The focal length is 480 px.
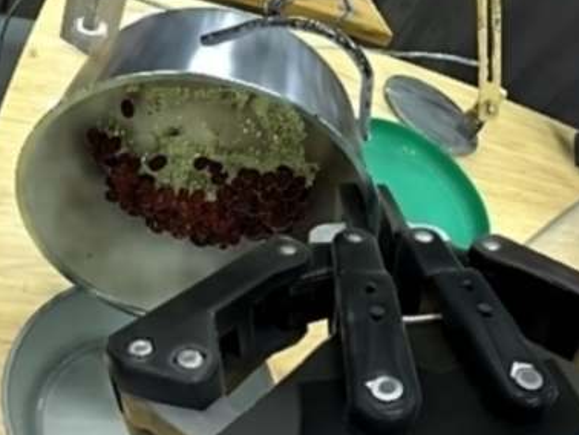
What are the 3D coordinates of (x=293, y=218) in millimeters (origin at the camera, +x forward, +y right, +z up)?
(209, 2, 0)

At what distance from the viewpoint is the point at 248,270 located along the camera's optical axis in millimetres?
112

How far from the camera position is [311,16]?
0.899 m

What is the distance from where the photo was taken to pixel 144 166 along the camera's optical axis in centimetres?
20.1

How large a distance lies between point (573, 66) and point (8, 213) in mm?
1475

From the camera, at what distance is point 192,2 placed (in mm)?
540

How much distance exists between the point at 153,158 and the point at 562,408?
0.560 feet

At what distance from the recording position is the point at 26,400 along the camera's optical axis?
20.5 cm

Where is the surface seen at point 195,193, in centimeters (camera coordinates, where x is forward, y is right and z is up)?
(20.5, -4.0, 1.0)

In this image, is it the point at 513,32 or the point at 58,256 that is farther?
the point at 513,32

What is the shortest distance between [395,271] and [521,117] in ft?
2.508

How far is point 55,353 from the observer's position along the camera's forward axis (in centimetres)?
23.0

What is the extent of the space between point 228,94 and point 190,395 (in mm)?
124

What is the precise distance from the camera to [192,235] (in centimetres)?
21.8

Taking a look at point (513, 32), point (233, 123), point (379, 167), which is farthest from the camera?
point (513, 32)

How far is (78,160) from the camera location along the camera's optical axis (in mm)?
187

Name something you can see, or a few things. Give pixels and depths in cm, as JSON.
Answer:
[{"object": "silver pot", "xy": [68, 173], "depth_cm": 17.8}, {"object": "red beans", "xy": [219, 239], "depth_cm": 21.3}]

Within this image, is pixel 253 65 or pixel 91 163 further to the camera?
pixel 91 163
